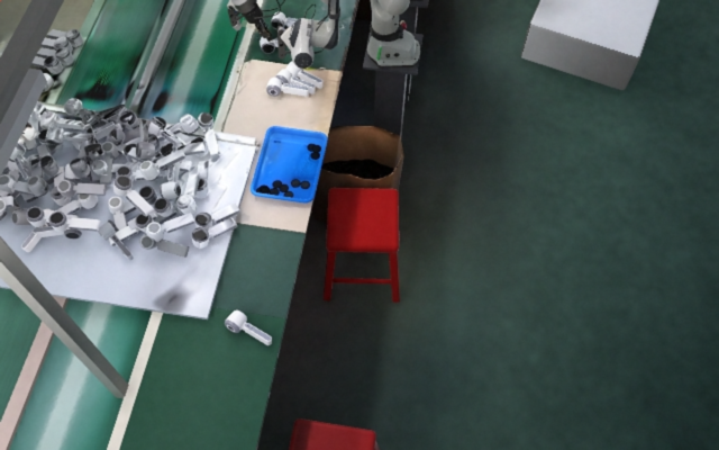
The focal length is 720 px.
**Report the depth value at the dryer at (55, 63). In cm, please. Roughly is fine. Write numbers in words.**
two hundred ninety-nine centimetres

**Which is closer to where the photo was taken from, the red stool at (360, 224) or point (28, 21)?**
point (28, 21)

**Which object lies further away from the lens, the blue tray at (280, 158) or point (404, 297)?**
point (404, 297)

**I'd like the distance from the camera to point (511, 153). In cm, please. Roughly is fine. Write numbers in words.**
three hundred seventy-seven centimetres

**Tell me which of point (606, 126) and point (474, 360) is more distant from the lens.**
point (606, 126)

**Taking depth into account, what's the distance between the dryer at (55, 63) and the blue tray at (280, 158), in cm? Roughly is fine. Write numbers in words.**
one hundred five centimetres

